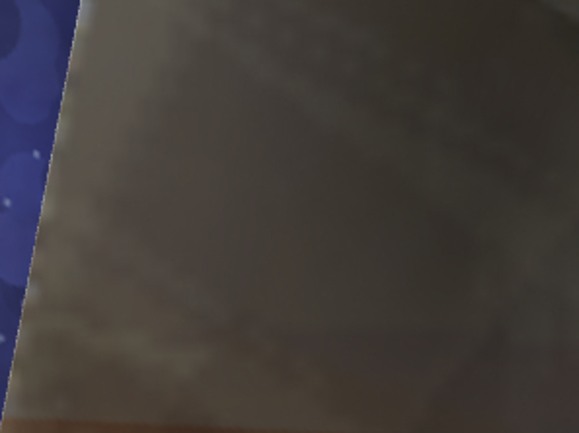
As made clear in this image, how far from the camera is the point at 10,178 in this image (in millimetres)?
255

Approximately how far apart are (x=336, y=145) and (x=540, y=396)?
1.41 inches

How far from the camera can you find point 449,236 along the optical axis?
0.15 metres

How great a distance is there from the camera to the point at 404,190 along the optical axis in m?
0.15

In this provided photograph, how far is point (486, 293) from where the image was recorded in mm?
153

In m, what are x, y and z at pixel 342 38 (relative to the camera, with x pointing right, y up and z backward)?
(0.006, 0.019, -0.152)

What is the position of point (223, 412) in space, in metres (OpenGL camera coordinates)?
(-0.008, -0.024, -0.173)

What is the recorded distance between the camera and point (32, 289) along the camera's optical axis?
7.15 inches

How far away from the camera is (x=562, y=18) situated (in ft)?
0.46

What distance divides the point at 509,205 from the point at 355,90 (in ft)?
0.07

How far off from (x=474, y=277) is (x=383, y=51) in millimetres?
27

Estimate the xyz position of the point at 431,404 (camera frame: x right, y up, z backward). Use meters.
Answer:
(0.016, -0.022, -0.160)

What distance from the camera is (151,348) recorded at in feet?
0.58

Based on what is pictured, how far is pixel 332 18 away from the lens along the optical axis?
0.15m

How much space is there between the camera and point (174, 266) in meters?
0.17

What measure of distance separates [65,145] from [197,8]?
26 mm
